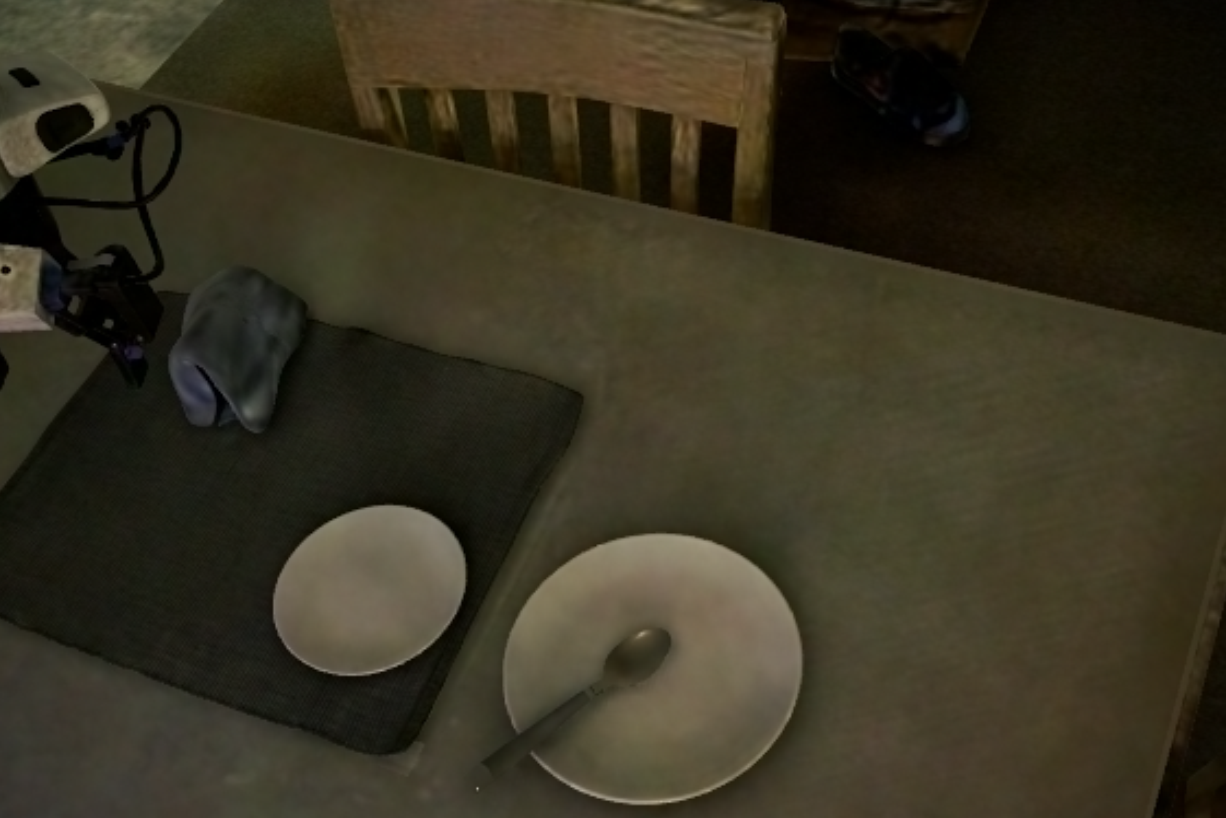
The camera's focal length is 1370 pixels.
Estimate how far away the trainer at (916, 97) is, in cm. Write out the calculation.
Physical size ≈ 29.5 cm
Edges: (837, 34), (967, 137)
Size in pixels = √((967 − 837)² + (137 − 34)²) = 166 px
Depth = focal length × physical size / size in pixels = 1370 × 29.5 / 166 = 243.5 cm
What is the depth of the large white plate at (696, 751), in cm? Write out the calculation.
Physical size ≈ 19.5 cm
Edges: (503, 669), (801, 669)
Size in pixels = 801 − 503 = 298 px
Depth = focal length × physical size / size in pixels = 1370 × 19.5 / 298 = 89.6 cm
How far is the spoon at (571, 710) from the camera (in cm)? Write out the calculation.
Physical size ≈ 16.5 cm
Edges: (472, 790), (668, 633)
Size in pixels = √((668 − 472)² + (790 − 633)²) = 251 px
Depth = focal length × physical size / size in pixels = 1370 × 16.5 / 251 = 90.1 cm
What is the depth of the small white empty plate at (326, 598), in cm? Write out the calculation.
Physical size ≈ 14.1 cm
Edges: (279, 635), (461, 544)
Size in pixels = √((461 − 279)² + (635 − 544)²) = 203 px
Depth = focal length × physical size / size in pixels = 1370 × 14.1 / 203 = 95.2 cm
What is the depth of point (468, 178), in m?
1.253
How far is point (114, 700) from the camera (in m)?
0.965
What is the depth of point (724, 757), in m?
0.855
